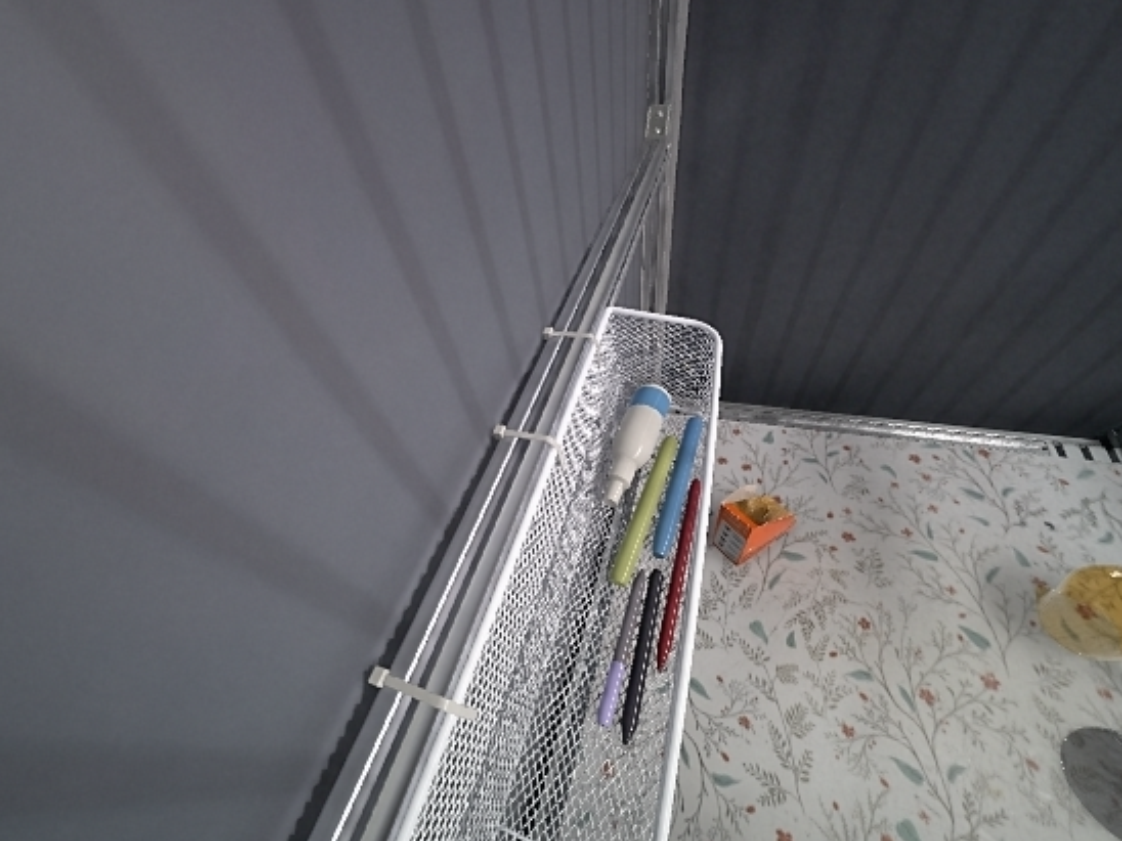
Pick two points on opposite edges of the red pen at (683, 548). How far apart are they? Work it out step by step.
Actual size ~ 14.2 cm
Opposite edges: (659, 670), (697, 478)
Size in the image = sqrt((697 - 659)**2 + (670 - 478)**2) = 196 px
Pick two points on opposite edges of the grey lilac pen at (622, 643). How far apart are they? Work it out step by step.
Actual size ~ 9.7 cm
Opposite edges: (602, 726), (641, 568)
Size in the image = sqrt((641 - 602)**2 + (726 - 568)**2) = 163 px
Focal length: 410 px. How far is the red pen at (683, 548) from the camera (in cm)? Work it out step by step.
Depth = focal length * actual size / size in the image = 410 * 14.2 / 196 = 29.7 cm
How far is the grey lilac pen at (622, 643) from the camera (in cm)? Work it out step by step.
Depth = focal length * actual size / size in the image = 410 * 9.7 / 163 = 24.4 cm
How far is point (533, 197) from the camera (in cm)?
25.3
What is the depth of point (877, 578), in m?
0.579
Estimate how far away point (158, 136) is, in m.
0.085
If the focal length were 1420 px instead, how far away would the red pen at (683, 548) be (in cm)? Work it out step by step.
Depth = focal length * actual size / size in the image = 1420 * 14.2 / 196 = 102.9 cm
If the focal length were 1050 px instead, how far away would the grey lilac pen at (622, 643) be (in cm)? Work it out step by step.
Depth = focal length * actual size / size in the image = 1050 * 9.7 / 163 = 62.5 cm
